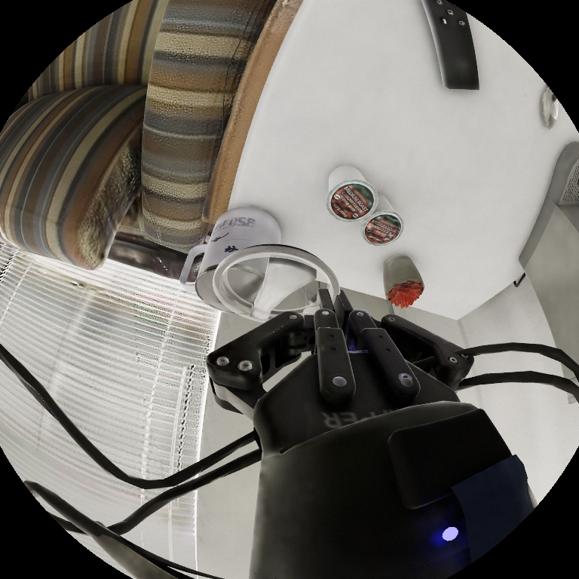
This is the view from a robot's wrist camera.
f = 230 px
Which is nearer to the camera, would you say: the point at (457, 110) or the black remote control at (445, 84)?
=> black remote control at (445, 84)
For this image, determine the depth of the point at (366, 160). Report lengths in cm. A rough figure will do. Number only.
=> 20
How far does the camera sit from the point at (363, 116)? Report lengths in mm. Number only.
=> 161
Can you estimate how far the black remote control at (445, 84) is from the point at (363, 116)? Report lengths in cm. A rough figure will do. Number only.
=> 9
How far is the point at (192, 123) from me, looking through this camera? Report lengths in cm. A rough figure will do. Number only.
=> 21
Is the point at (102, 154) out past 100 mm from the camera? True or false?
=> true
